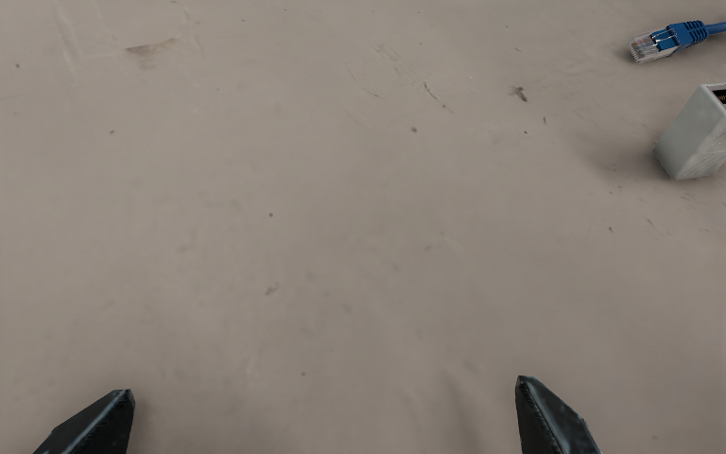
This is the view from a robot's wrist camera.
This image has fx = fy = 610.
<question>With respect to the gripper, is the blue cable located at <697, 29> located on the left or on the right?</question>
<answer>right</answer>
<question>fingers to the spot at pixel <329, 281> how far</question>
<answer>58 millimeters</answer>
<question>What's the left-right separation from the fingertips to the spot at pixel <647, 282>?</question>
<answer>right 106 millimeters</answer>
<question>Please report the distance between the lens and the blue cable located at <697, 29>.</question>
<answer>287 millimeters</answer>
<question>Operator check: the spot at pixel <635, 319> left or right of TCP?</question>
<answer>right</answer>
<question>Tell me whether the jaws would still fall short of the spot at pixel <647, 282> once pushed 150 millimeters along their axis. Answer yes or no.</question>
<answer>no</answer>
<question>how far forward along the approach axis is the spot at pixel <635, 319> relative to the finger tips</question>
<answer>53 millimeters</answer>
